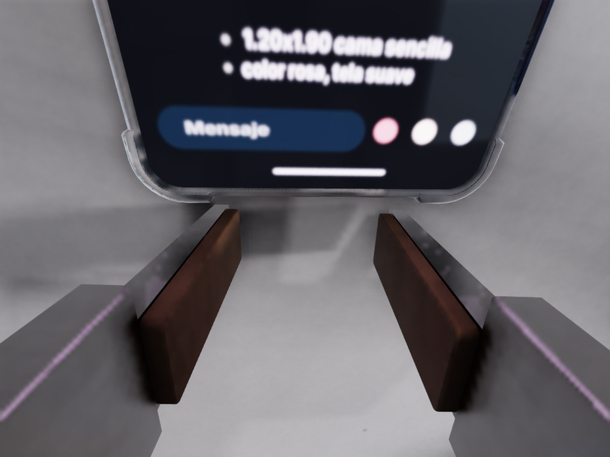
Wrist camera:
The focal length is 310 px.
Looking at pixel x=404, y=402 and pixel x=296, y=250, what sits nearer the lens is pixel x=296, y=250.
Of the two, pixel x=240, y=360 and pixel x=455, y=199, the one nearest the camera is pixel x=455, y=199.
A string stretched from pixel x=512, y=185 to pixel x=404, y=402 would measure 12.2 centimeters.
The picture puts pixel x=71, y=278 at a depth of 9.6 centimeters.
